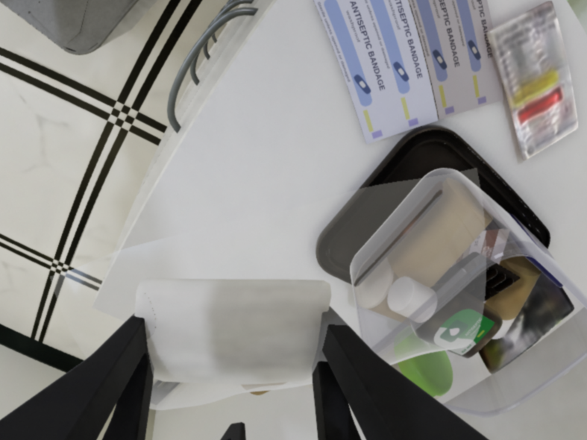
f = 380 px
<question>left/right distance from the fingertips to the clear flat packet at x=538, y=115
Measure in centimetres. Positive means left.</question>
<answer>-19</answer>
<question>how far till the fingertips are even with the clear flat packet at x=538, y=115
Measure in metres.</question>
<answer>0.12</answer>
